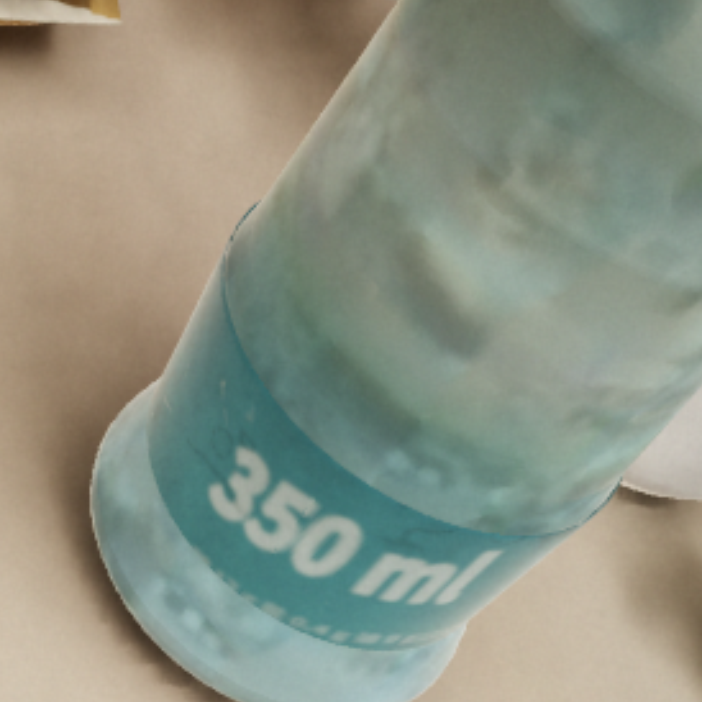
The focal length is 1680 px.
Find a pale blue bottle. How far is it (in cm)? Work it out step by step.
Location: (357, 421)
Endpoints: (297, 150), (671, 419)
Size in pixels = √((671 - 297)² + (419 - 150)²) = 461 px
Actual size ≈ 6.1 cm
Depth = focal length · actual size / size in pixels = 1680 · 6.1 / 461 = 22.2 cm
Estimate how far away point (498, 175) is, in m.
0.20
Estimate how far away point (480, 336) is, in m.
0.21
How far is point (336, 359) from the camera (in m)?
0.22
